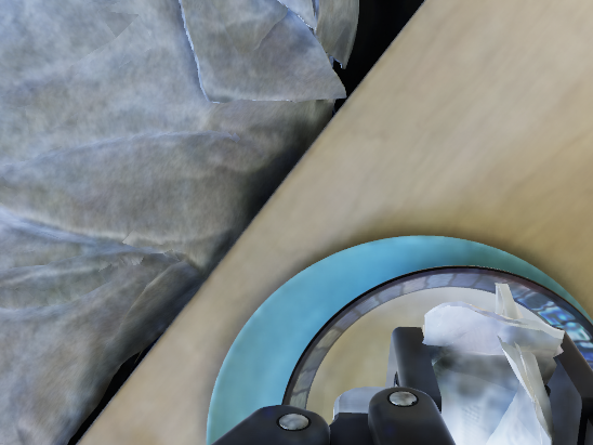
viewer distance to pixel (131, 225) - 380 millimetres.
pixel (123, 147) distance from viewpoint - 341 millimetres.
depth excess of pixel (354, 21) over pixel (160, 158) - 74 millimetres.
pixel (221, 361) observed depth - 454 millimetres.
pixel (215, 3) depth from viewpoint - 325 millimetres.
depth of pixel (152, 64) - 321 millimetres.
